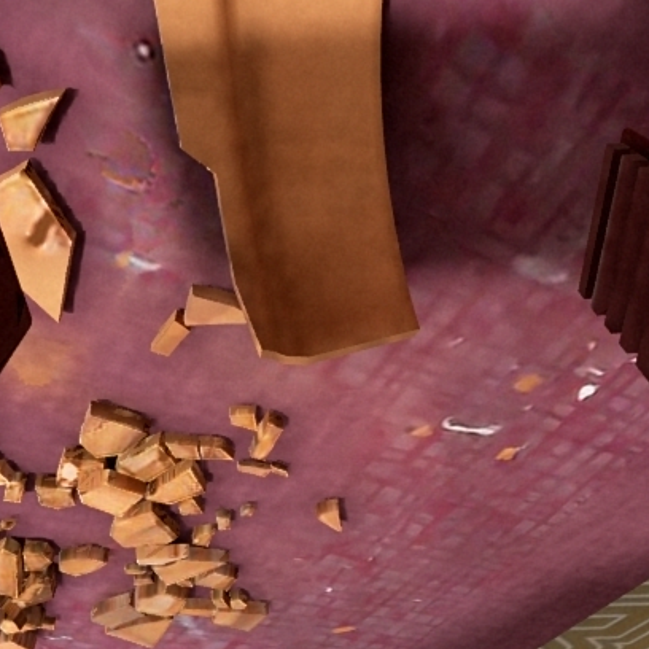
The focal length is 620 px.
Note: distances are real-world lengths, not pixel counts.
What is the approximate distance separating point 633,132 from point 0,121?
97 mm

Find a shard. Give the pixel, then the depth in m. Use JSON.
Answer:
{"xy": [107, 436], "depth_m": 0.158}

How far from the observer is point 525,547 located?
0.716 ft

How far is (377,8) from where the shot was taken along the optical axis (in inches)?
3.73

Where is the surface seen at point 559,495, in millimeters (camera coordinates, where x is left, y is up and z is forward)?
(-75, -54, 198)

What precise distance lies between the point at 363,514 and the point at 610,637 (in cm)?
15.8

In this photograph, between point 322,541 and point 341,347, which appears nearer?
point 341,347

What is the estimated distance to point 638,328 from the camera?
68 millimetres

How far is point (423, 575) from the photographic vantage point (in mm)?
226

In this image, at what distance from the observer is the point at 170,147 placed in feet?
0.373

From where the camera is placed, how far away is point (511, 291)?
0.141 m

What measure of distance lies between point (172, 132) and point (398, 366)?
7.8cm

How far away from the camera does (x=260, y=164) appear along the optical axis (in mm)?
101

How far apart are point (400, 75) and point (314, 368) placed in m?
0.073

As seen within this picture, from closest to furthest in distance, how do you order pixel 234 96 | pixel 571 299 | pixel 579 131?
pixel 234 96
pixel 579 131
pixel 571 299

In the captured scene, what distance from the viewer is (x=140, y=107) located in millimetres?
108

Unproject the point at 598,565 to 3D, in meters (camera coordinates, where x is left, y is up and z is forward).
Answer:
(-0.101, -0.088, 0.230)

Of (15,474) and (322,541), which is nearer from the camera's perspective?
(15,474)
